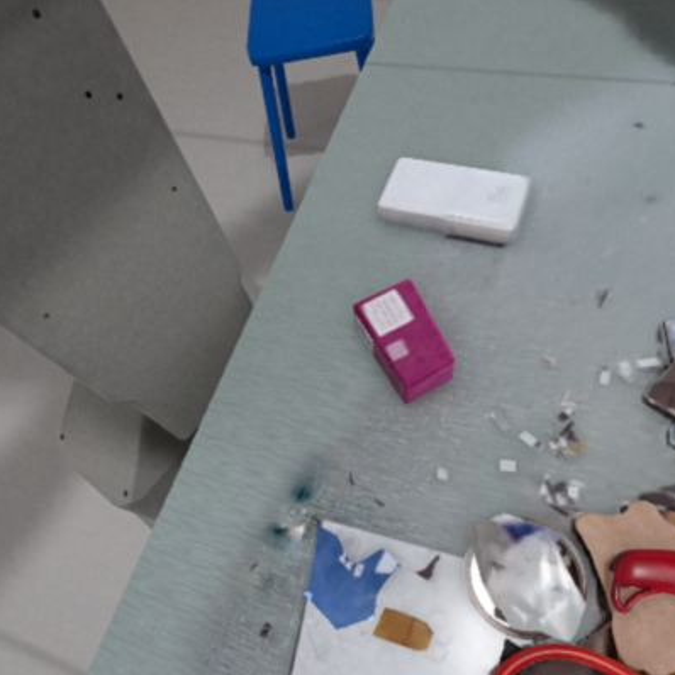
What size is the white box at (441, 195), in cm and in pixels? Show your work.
Real size ≈ 13.8 cm
Edges: (386, 185), (523, 212)
Apparent size = sqrt((523 - 386)^2 + (212 - 185)^2) = 140 px
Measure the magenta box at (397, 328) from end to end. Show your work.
Real size ≈ 9.8 cm
Edges: (377, 293), (431, 389)
Apparent size = sqrt((431 - 377)^2 + (389 - 293)^2) = 110 px
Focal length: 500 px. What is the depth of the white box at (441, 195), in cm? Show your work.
Distance from the camera = focal length * real size / apparent size = 500 * 13.8 / 140 = 49.3 cm
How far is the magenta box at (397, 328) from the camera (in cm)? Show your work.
Distance from the camera = focal length * real size / apparent size = 500 * 9.8 / 110 = 44.5 cm
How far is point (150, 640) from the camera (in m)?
0.396
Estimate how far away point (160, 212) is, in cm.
39.3
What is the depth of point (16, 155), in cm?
29.3
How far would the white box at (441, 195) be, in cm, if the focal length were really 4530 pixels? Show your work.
Distance from the camera = focal length * real size / apparent size = 4530 * 13.8 / 140 = 446.5 cm
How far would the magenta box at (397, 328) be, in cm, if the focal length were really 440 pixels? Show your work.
Distance from the camera = focal length * real size / apparent size = 440 * 9.8 / 110 = 39.2 cm
